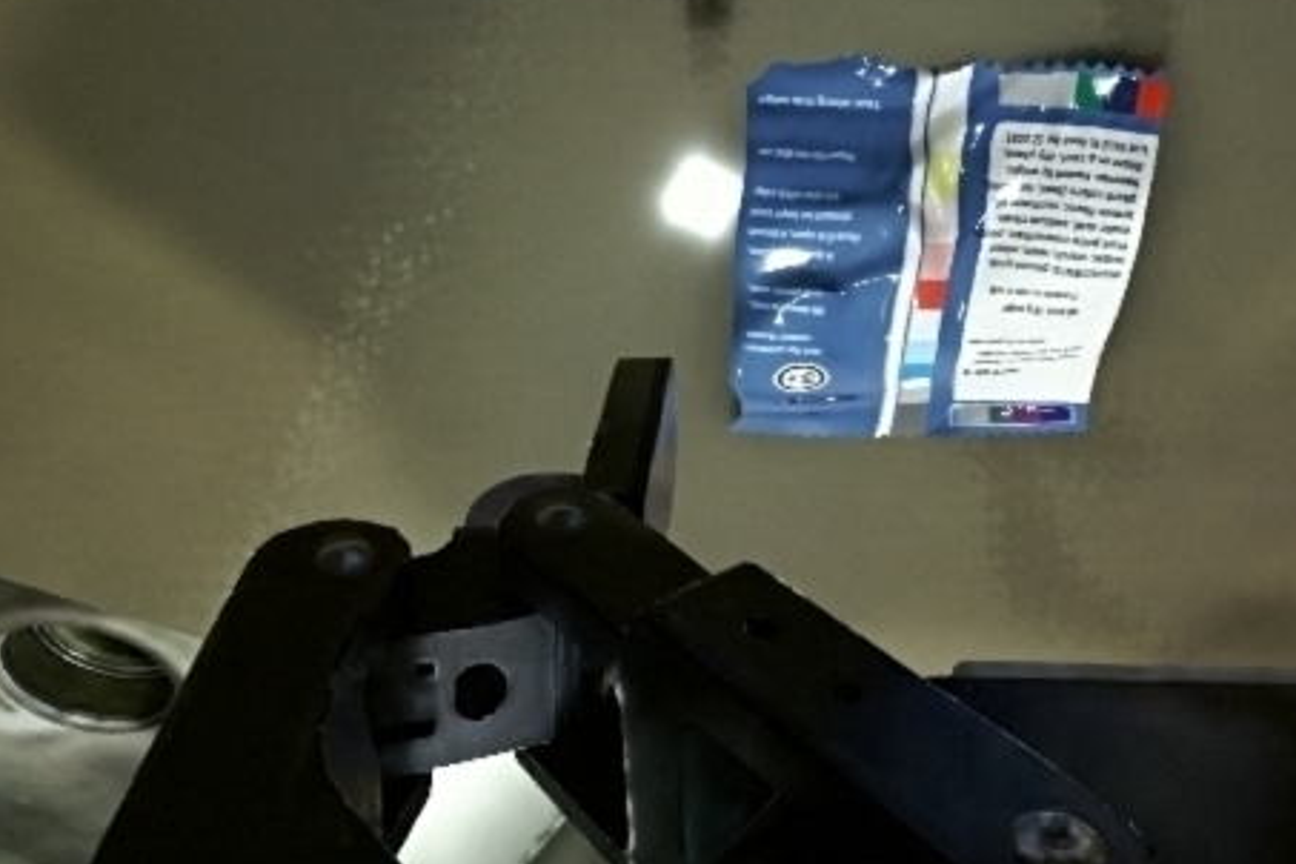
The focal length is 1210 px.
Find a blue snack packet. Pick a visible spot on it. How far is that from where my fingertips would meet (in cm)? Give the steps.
Where the fingertips would meet: at (985, 386), depth ≈ 17.2 cm
Blue snack packet: at (951, 213), depth ≈ 19.9 cm
Ahead = object depth - fingertip depth = 19.9 - 17.2 = 2.7 cm
Right of the fingertips ≈ -0.1 cm
Down from the fingertips ≈ -2.6 cm
Total distance = sqrt(ahead^2 + right^2 + down^2) = sqrt(2.7^2 + (-0.1)^2 + (-2.6)^2) = 3.7 cm
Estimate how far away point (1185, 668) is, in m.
0.099
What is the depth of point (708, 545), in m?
0.258
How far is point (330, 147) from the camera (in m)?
0.201
